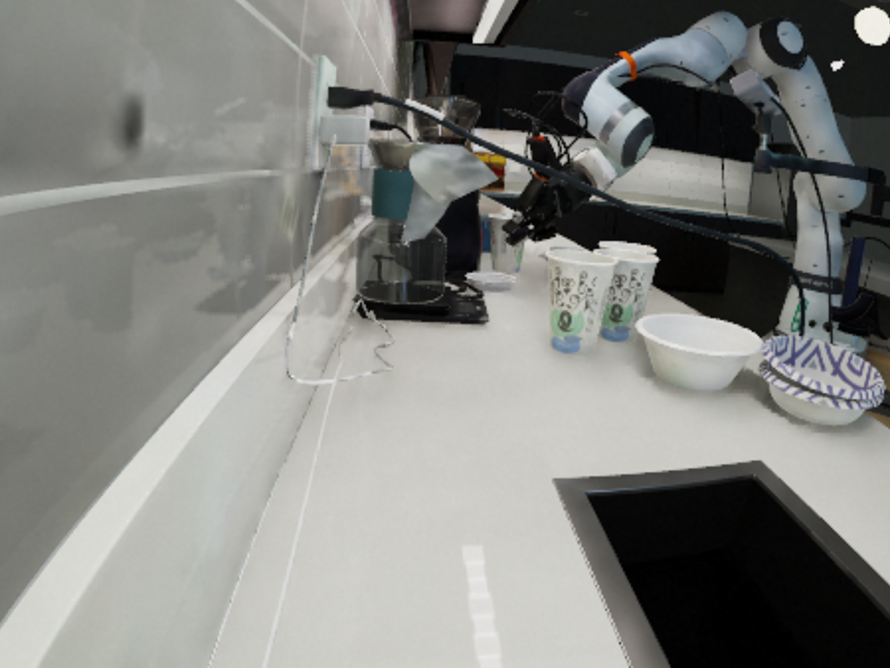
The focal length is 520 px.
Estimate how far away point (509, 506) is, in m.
0.32
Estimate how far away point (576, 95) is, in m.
0.87
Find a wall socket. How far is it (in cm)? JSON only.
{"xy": [325, 72], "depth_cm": 46.5}
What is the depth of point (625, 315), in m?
0.66
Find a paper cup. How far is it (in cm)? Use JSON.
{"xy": [578, 275], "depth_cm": 58.3}
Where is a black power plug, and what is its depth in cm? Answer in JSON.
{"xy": [366, 99], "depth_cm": 49.5}
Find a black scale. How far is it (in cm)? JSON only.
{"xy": [461, 309], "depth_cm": 74.3}
